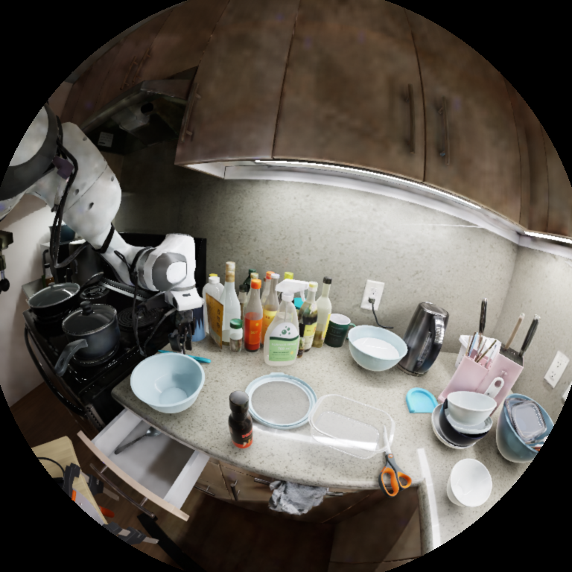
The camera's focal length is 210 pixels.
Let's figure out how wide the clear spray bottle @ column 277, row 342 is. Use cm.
~9.7 cm

